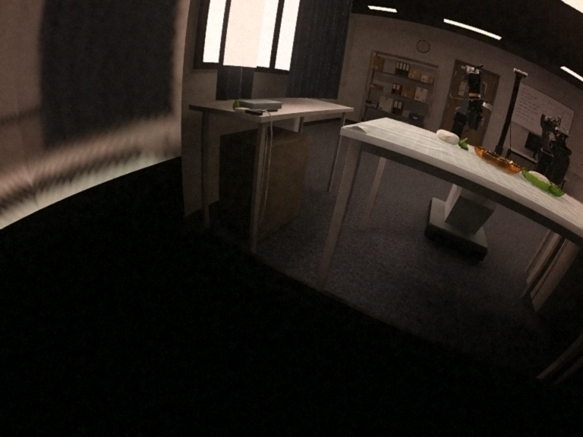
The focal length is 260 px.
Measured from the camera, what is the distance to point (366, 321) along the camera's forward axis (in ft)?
3.32

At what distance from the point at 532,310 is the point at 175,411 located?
2035 millimetres

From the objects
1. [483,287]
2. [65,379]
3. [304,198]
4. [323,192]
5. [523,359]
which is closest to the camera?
[65,379]

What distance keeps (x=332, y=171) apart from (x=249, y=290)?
1.27m

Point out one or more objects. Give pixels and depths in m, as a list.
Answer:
- amber plate [491, 160]: 0.804 m
- green plate [541, 183]: 0.695 m
- white radish [445, 138]: 1.005 m

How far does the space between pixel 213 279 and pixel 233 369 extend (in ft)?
1.53

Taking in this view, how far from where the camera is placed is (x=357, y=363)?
87.3 centimetres

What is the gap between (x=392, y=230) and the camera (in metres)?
1.77

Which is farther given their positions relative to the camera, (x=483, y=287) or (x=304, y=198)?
(x=304, y=198)

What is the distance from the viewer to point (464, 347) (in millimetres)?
934

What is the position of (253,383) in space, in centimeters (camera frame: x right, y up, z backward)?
(-13.1, -56.2, -76.0)

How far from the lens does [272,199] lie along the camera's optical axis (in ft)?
4.57

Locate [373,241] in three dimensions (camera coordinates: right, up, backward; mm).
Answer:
(523, -148, -1613)

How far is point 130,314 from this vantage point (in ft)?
2.92

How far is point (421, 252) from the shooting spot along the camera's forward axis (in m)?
1.58

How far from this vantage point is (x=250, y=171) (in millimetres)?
1237

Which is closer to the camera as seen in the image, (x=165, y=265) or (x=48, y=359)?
(x=48, y=359)

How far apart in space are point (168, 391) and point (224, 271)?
2.096 ft
